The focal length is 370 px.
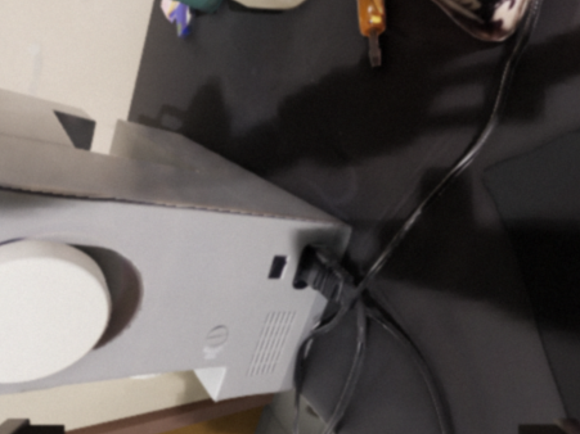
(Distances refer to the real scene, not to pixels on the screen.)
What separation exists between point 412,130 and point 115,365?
0.268 meters

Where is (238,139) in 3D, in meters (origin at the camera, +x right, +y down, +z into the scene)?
(-0.068, -0.102, 0.491)

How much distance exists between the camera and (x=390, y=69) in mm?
312

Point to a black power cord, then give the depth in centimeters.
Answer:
(315,275), 29.2 centimeters

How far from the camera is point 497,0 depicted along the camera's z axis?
0.212 m

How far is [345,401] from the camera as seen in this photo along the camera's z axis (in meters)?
0.291

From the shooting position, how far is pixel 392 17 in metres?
0.316

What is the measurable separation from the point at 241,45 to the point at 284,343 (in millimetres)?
397

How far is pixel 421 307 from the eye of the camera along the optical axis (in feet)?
0.883

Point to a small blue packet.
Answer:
(183,31)

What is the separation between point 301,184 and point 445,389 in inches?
8.67

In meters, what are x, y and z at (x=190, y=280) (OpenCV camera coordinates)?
(-0.066, 0.042, 0.251)

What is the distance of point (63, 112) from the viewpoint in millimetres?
436

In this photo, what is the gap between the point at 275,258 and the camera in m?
0.288

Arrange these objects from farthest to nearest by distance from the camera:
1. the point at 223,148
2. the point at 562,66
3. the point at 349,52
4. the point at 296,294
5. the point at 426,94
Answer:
the point at 223,148 > the point at 349,52 > the point at 296,294 > the point at 426,94 > the point at 562,66

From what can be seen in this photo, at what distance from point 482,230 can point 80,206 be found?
239mm

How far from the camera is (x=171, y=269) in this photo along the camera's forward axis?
24.0 cm

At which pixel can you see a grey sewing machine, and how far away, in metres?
(154, 274), 0.234 metres

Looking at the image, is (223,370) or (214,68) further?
(214,68)

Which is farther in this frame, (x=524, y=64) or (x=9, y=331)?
(x=524, y=64)
